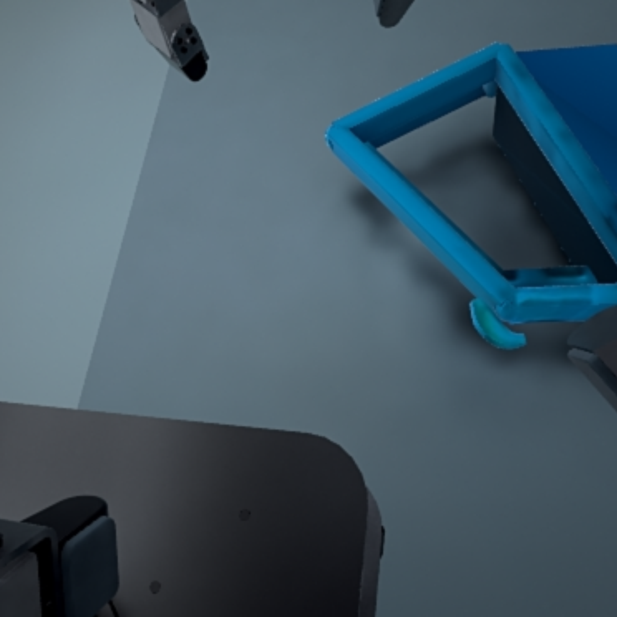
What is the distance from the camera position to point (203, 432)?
0.790 m

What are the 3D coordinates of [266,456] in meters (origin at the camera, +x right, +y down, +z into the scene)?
(-0.050, 0.173, 0.763)

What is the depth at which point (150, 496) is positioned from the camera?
0.767 m

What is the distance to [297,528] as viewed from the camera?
72.2 centimetres

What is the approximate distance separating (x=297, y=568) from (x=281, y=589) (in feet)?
0.091

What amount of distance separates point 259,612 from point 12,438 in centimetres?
39.3

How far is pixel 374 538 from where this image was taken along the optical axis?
86.9 centimetres

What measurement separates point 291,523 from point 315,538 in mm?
32

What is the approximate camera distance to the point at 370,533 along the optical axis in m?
0.872

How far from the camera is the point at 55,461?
808 millimetres

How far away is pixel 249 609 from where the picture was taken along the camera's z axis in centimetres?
69.4

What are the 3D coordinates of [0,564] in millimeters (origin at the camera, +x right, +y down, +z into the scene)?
(-64, 53, 133)

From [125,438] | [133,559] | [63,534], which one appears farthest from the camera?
[125,438]

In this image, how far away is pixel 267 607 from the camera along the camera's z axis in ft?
2.270

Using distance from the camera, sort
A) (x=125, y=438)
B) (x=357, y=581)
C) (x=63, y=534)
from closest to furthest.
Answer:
1. (x=63, y=534)
2. (x=357, y=581)
3. (x=125, y=438)

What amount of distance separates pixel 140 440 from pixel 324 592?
0.932 feet

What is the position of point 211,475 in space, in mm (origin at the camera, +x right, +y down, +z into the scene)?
(-115, 196, 765)

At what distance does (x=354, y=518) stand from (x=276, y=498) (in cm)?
9.0

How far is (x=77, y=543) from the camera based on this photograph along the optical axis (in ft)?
0.501

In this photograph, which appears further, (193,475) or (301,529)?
(193,475)

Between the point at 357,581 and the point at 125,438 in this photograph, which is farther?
the point at 125,438

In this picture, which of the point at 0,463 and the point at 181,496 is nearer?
the point at 181,496

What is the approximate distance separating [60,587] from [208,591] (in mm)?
610
